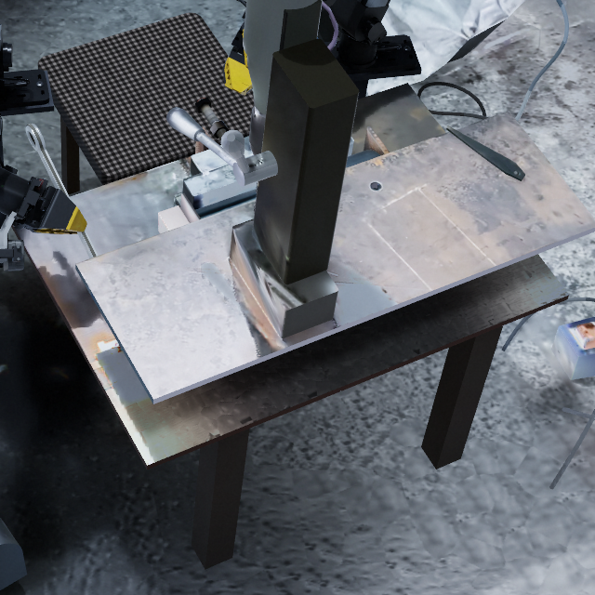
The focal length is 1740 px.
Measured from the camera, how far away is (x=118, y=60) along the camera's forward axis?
3.03 metres

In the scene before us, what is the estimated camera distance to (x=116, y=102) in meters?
2.97

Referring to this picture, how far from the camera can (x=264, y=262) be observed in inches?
92.58

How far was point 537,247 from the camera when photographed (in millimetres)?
2501

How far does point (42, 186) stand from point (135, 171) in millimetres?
474

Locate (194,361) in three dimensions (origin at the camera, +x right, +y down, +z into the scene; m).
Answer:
(-0.137, 0.085, 2.326)

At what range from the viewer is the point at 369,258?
2460 millimetres

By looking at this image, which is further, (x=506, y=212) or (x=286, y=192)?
(x=506, y=212)

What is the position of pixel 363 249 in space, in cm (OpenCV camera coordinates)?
(9.3, -6.8, 246.9)

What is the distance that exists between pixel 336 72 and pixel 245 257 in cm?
37.3

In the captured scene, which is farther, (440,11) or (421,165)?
(440,11)

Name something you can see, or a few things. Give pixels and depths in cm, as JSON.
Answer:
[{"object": "dark drill stand", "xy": [282, 143], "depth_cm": 216.8}, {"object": "cord", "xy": [564, 12], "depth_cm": 305.4}, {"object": "brown plate", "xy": [371, 141], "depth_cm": 263.9}, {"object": "silver wrench", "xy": [53, 174], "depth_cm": 245.2}, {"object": "dark pointed blade", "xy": [473, 144], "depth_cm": 260.5}, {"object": "thin dark grey strand", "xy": [575, 449], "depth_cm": 300.2}]

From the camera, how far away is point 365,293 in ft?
7.95

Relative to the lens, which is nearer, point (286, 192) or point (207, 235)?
point (286, 192)

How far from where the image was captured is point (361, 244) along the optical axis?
8.116 ft

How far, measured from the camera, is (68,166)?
3.19 metres

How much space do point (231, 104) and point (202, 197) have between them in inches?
18.13

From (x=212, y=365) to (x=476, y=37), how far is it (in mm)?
1376
